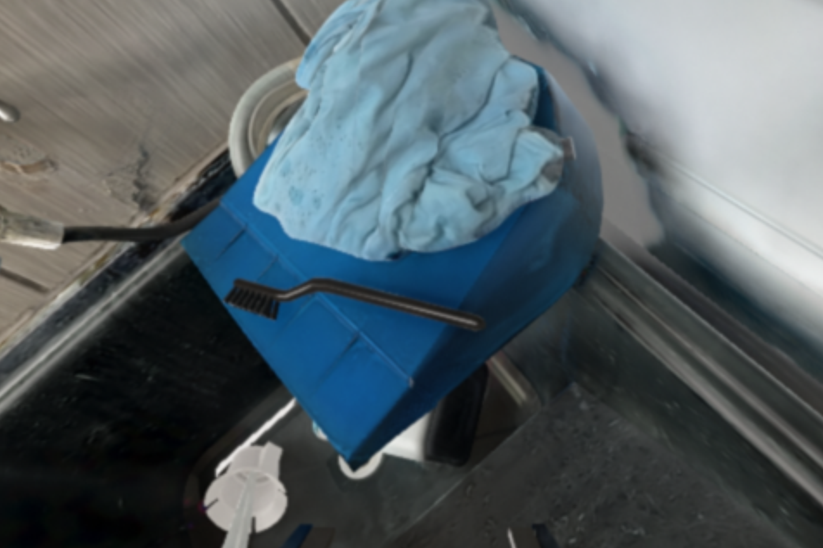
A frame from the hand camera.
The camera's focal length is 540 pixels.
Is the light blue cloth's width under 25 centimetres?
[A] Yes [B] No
[A]
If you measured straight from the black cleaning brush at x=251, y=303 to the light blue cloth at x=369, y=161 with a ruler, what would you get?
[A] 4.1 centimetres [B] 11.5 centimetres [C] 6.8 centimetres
[B]
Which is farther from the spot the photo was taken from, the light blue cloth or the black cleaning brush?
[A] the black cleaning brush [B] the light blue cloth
[A]
